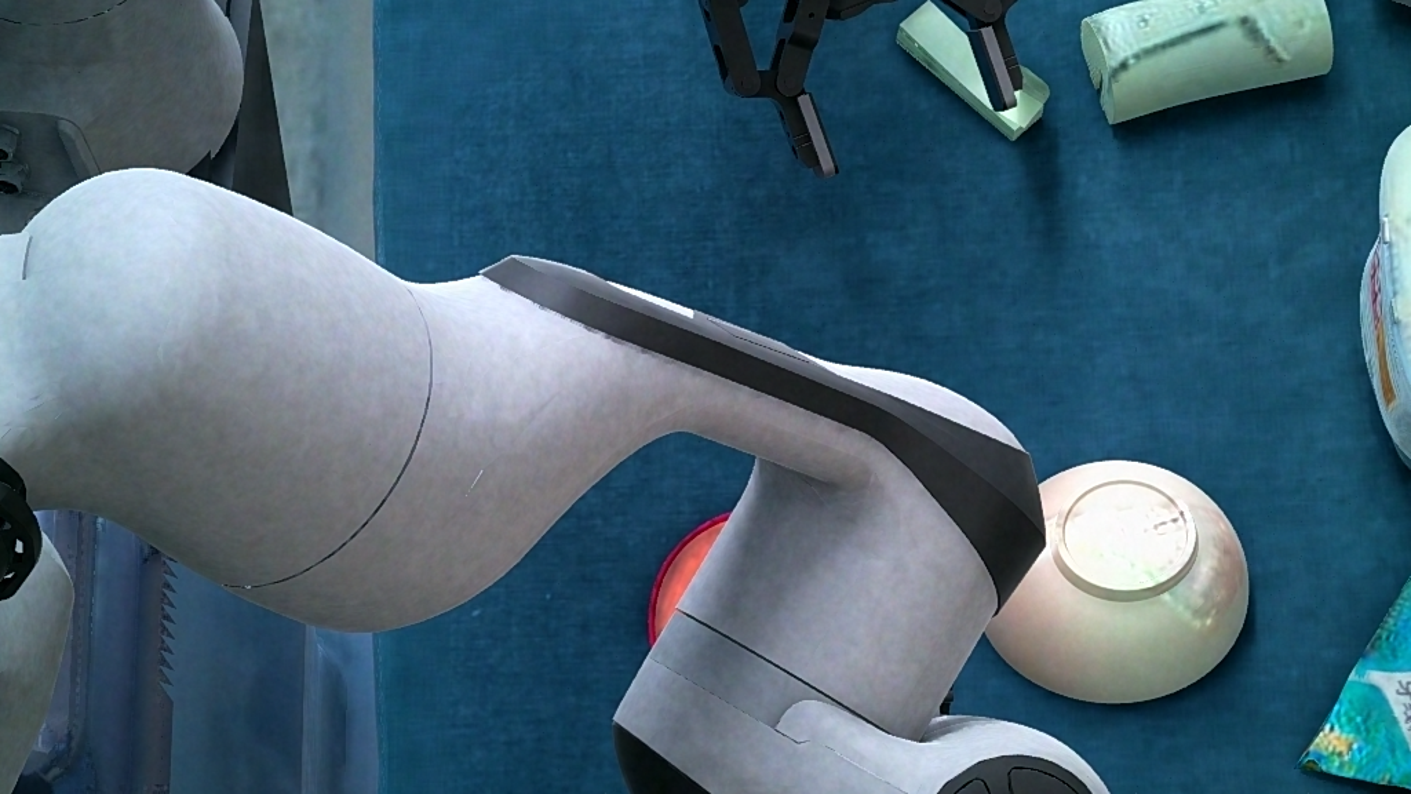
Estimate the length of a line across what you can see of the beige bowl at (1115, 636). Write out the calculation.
Physical size ≈ 10.6 cm
Edges: (1085, 701), (1172, 473)
Size in pixels = √((1172 - 1085)² + (701 - 473)²) = 244 px
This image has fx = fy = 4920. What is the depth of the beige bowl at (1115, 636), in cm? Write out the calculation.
Depth = focal length · physical size / size in pixels = 4920 · 10.6 / 244 = 213.7 cm
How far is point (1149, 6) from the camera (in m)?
2.254
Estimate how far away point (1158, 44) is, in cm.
224.2
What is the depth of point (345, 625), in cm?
152.4
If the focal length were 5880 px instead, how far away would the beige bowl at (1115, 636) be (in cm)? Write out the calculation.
Depth = focal length · physical size / size in pixels = 5880 · 10.6 / 244 = 255.4 cm
